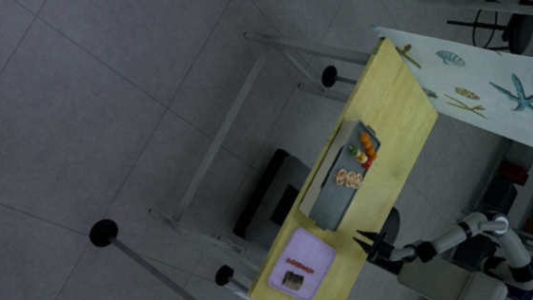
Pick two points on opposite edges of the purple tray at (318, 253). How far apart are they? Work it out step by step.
True span ≈ 22.4 cm
Edges: (287, 293), (317, 238)
Span in pixels = √((317 − 287)² + (293 − 238)²) = 63 px
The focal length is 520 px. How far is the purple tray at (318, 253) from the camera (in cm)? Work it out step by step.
Depth = focal length × true span / span in pixels = 520 × 22.4 / 63 = 184.9 cm
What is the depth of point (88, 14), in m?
1.761
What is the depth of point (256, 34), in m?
2.223
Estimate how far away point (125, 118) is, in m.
1.989
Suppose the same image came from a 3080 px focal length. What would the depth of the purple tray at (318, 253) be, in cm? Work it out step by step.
Depth = focal length × true span / span in pixels = 3080 × 22.4 / 63 = 1095.1 cm
